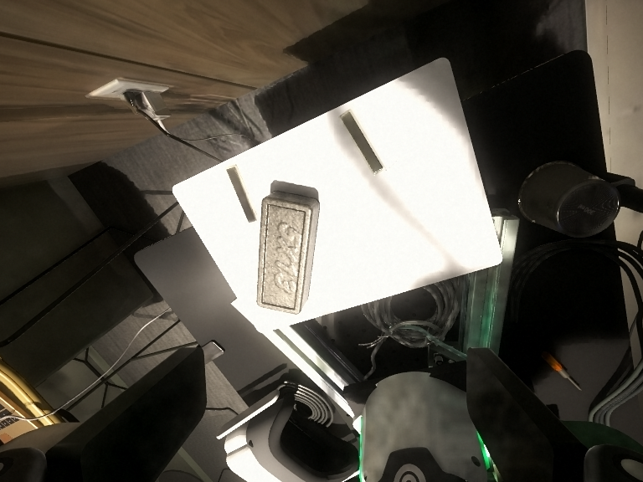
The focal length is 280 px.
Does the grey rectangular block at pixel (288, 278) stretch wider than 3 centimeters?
Yes.
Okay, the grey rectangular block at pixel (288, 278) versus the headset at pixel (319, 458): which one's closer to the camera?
The grey rectangular block.
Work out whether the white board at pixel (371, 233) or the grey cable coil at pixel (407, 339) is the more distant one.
The grey cable coil.
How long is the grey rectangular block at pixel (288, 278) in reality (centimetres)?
Roughly 13.0 centimeters.
